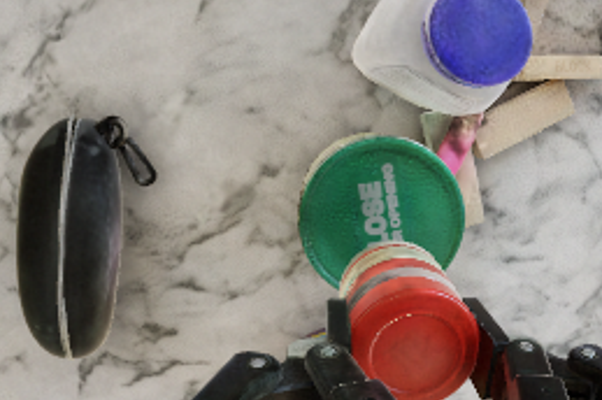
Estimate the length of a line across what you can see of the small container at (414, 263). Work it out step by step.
Real size ≈ 3.8 cm
Edge pixels: (339, 282), (438, 263)
Apparent size = √((438 - 339)² + (282 - 263)²) = 101 px
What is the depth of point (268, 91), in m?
0.276
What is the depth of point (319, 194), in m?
0.230
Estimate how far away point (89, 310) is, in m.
0.254
